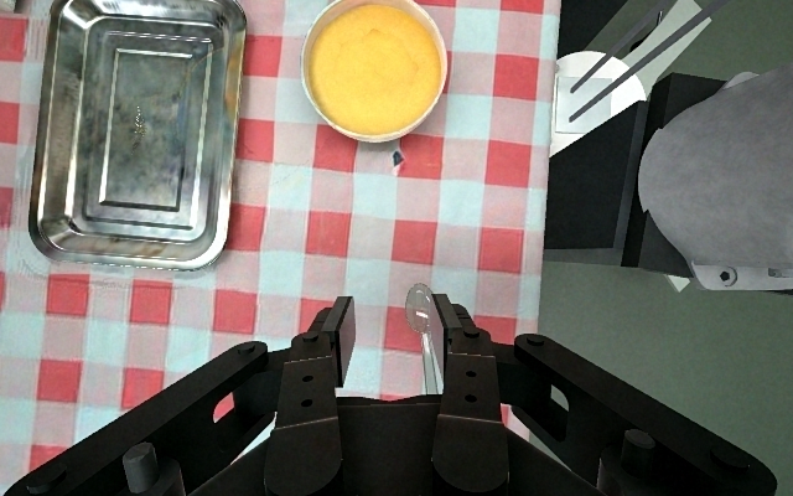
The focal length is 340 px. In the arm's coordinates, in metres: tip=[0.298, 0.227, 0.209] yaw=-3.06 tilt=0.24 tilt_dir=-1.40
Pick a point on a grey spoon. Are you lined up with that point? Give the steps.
Grey spoon: pixel (414, 313)
Spot straight below the gripper: (398, 284)
Gap right in the picture ≈ 0.014 m
Gap up in the picture ≈ -0.027 m
Picture right, in the arm's axes = (cos(yaw), sin(yaw)) = (cos(-3.06), sin(-3.06)) = (-0.997, -0.082)
Picture up, in the arm's axes = (-sin(yaw), cos(yaw)) = (0.082, -0.997)
Move = gap right × picture right + gap up × picture up = 0.014 × (-0.997, -0.082) + (-0.027) × (0.082, -0.997) = (-0.016, 0.026) m
New position = tip + move = (0.298, 0.227) + (-0.016, 0.026) = (0.282, 0.253) m
Distance to move = √((-0.016)² + 0.026²) = 0.031 m
Lined up (within 0.02 m)? 0.031 ≥ 0.02, so no
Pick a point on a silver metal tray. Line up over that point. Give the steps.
Silver metal tray: pixel (102, 187)
Spot straight below the gripper: (398, 284)
Gap right in the picture ≈ -0.277 m
Gap up in the picture ≈ 0.098 m
Picture right, in the arm's axes = (cos(yaw), sin(yaw)) = (cos(-3.06), sin(-3.06)) = (-0.997, -0.082)
Picture up, in the arm's axes = (-sin(yaw), cos(yaw)) = (0.082, -0.997)
Move = gap right × picture right + gap up × picture up = -0.277 × (-0.997, -0.082) + 0.098 × (0.082, -0.997) = (0.284, -0.075) m
New position = tip + move = (0.298, 0.227) + (0.284, -0.075) = (0.582, 0.152) m
Distance to move = √(0.284² + (-0.075)²) = 0.294 m
Already lined up (within 0.02 m)? 0.294 ≥ 0.02, so no
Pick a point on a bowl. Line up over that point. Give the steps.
Bowl: pixel (306, 52)
Spot straight below the gripper: (398, 284)
Gap right in the picture ≈ -0.067 m
Gap up in the picture ≈ 0.190 m
Picture right, in the arm's axes = (cos(yaw), sin(yaw)) = (cos(-3.06), sin(-3.06)) = (-0.997, -0.082)
Picture up, in the arm's axes = (-sin(yaw), cos(yaw)) = (0.082, -0.997)
Move = gap right × picture right + gap up × picture up = -0.067 × (-0.997, -0.082) + 0.190 × (0.082, -0.997) = (0.082, -0.184) m
New position = tip + move = (0.298, 0.227) + (0.082, -0.184) = (0.380, 0.043) m
Distance to move = √(0.082² + (-0.184)²) = 0.201 m
Already lined up (within 0.02 m)? 0.201 ≥ 0.02, so no
